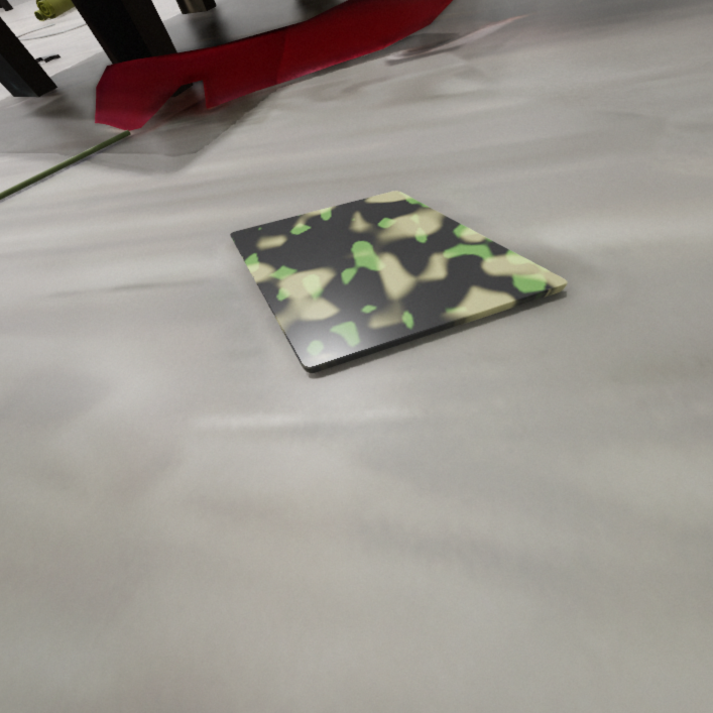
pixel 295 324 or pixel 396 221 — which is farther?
pixel 396 221

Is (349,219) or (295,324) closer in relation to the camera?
(295,324)

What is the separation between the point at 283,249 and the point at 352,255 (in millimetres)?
39

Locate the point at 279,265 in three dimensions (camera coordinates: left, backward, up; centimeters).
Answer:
(3.9, -14.1, 4.8)

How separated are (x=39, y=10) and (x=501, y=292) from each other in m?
1.709

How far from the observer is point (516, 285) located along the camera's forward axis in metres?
0.113

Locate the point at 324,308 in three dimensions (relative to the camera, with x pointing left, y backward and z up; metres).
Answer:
(0.014, -0.123, 0.023)

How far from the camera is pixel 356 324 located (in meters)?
0.116

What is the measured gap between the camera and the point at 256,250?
0.150 meters

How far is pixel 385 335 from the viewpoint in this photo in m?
0.111

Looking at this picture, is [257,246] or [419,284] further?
[257,246]

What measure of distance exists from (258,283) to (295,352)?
0.048 meters

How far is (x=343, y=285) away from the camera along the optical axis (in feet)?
0.419

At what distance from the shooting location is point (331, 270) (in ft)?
0.439

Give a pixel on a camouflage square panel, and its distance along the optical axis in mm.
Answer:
[394, 254], 133 mm

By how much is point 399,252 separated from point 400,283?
0.020 m

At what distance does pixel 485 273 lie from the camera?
119 mm

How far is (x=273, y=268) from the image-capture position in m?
0.141
